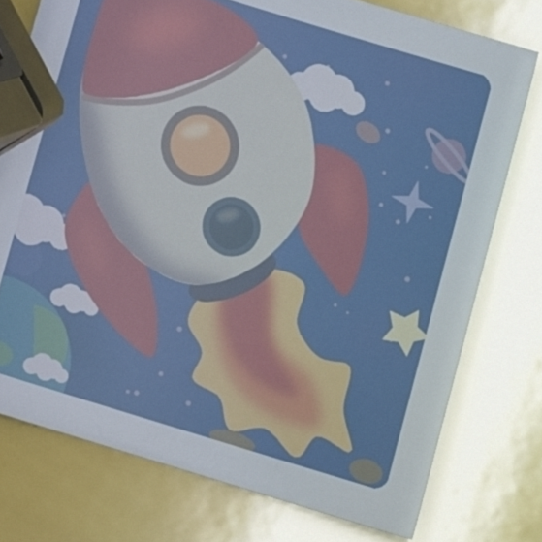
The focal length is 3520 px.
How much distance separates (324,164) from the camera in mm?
533

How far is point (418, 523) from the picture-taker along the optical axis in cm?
53.1

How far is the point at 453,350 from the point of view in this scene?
528 mm

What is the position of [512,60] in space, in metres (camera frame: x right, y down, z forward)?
(0.036, -0.032, 0.532)

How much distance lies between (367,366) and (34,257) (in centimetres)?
5.3

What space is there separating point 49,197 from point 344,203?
1.75 inches

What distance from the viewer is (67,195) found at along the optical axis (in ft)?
1.742

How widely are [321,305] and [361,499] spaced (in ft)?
0.098

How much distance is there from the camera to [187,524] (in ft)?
1.739

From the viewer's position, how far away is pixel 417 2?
0.536m

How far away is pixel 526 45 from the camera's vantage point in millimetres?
536

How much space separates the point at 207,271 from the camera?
0.532m

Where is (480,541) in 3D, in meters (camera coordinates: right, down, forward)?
(0.032, 0.041, 0.531)

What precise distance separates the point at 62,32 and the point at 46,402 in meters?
0.056
